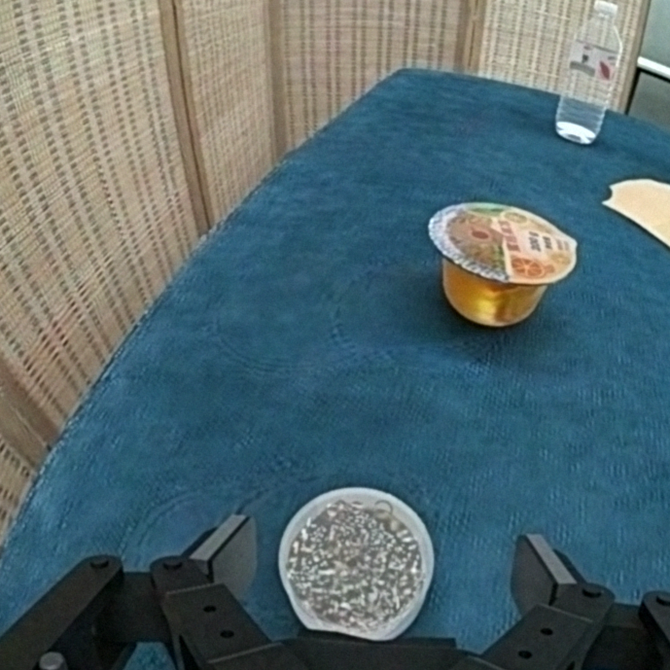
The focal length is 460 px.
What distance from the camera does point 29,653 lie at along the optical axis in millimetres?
55

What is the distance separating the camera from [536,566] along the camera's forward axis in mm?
105

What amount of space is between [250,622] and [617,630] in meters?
0.08

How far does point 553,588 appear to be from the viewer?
9.0 centimetres

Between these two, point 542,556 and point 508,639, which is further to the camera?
point 542,556

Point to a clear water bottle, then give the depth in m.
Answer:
(584,69), 0.513 m

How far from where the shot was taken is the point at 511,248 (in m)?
0.26

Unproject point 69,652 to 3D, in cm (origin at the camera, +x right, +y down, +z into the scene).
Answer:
(-5.4, 5.6, 6.3)

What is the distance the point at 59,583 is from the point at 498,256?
0.25m

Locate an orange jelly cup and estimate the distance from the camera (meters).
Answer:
(496,288), 0.251 meters

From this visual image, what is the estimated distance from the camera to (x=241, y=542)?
0.411 ft

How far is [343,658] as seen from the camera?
0.215ft

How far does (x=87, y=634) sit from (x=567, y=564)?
126 millimetres

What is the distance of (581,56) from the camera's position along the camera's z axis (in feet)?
1.66

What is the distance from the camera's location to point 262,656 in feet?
0.18

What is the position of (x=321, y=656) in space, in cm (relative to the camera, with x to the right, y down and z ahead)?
(-0.4, 5.5, 6.6)

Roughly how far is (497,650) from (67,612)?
0.271 feet

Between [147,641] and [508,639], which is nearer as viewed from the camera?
[508,639]
